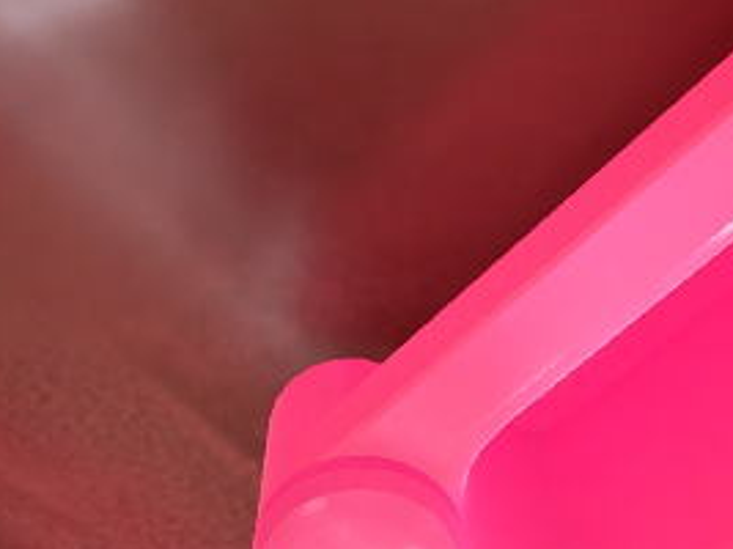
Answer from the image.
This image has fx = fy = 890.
- Verify: the point at (695, 306) has smaller depth from the camera than the point at (668, 155). Reply YES or NO.
- NO.
- Need depth of the point at (715, 75) from the camera. Answer in a sentence.
- The point at (715, 75) appears at a camera distance of 112 millimetres.
- The point at (284, 481) and the point at (715, 75): distance? Answer in a sentence.
- The point at (284, 481) and the point at (715, 75) are 75 millimetres apart.
- What's the depth of the point at (284, 481) in this frame? Answer in a sentence.
- In this image, the depth of the point at (284, 481) is roughly 119 millimetres.
- what is distance of the point at (498, 424) to the camera
Answer in a sentence.
- Relative to the camera, the point at (498, 424) sits at a depth of 118 millimetres.
- Between the point at (684, 542) and the point at (391, 402), which is further from where the shot was taken? Answer in a sentence.
- Given the point at (391, 402) and the point at (684, 542), the farther one from the lens is the point at (684, 542).
